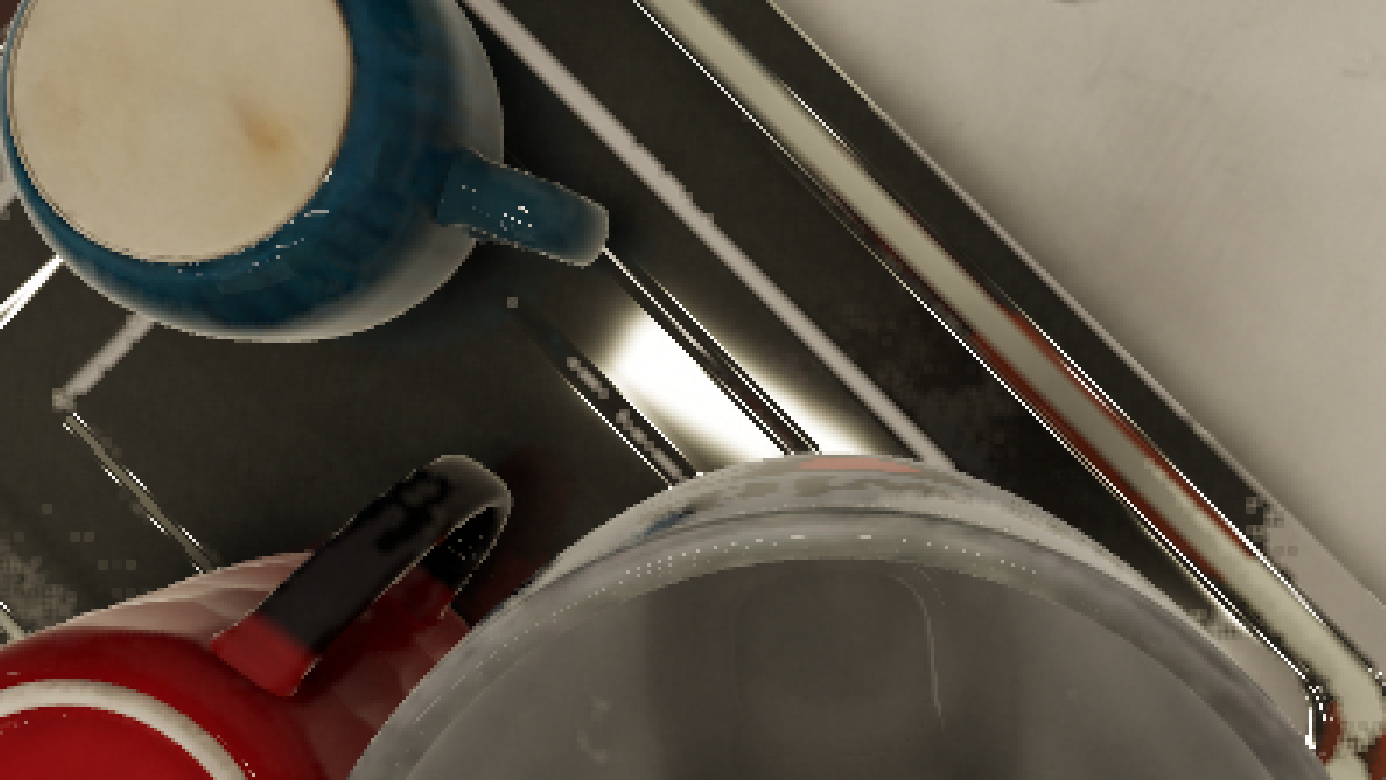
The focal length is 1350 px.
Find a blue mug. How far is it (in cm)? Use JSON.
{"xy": [337, 187], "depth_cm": 23.4}
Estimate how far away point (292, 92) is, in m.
0.233
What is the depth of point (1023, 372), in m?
0.287
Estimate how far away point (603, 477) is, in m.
0.292
